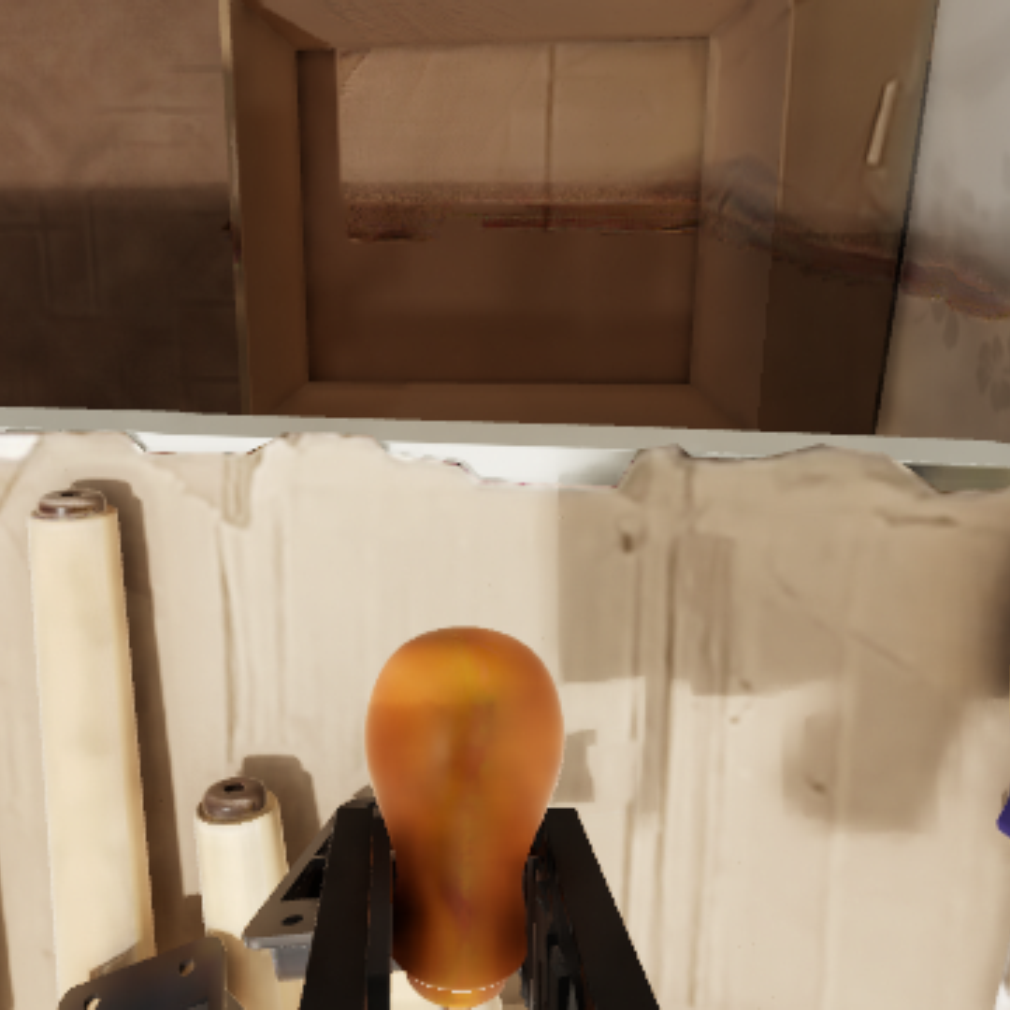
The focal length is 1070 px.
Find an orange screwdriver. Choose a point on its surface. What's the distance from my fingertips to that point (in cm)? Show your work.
Where the fingertips would meet: pixel (456, 886), depth ~ 18.7 cm
Orange screwdriver: pixel (430, 736), depth ~ 15.2 cm
Ahead = object depth - fingertip depth = 15.2 - 18.7 = -3.5 cm
Right of the fingertips ~ -0.5 cm
Down from the fingertips ~ -3.4 cm
Distance = sqrt(ahead**2 + right**2 + down**2) = sqrt((-3.5)**2 + (-0.5)**2 + (-3.4)**2) = 4.9 cm
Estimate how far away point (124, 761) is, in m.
0.30
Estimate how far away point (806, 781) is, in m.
0.28
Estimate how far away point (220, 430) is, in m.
0.30
